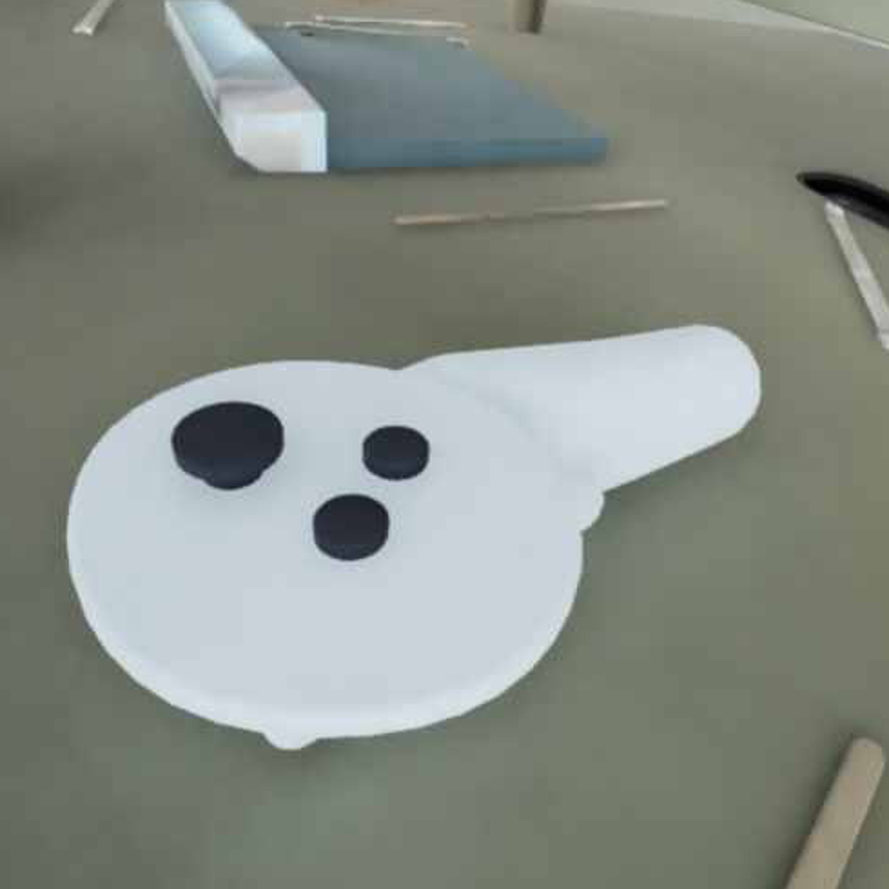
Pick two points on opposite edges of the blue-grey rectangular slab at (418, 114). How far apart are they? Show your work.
True size: about 20.9 cm
Opposite edges: (194, 77), (607, 146)
Size in pixels = sqrt((607 - 194)^2 + (146 - 77)^2) = 419 px
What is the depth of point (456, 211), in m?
0.309
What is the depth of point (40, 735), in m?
0.112
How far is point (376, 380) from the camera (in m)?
0.132
